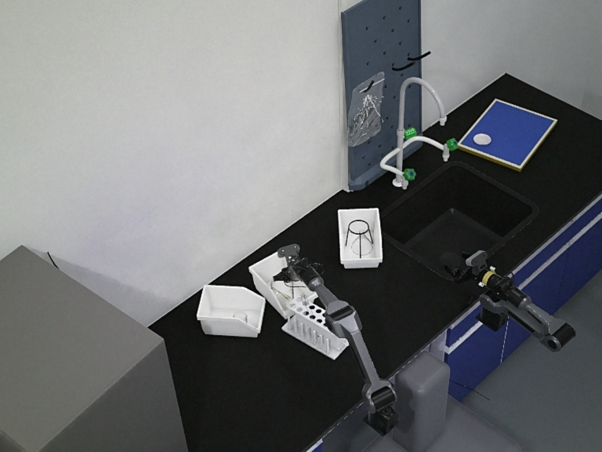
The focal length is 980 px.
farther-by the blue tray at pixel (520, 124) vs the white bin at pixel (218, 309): 2.2 ft
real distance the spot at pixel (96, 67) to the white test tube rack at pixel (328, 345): 4.2 ft
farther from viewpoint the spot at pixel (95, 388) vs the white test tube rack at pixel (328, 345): the white test tube rack at pixel (328, 345)
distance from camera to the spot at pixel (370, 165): 13.3 ft
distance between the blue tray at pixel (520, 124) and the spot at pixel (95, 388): 8.1 ft
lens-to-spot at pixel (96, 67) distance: 9.2 ft
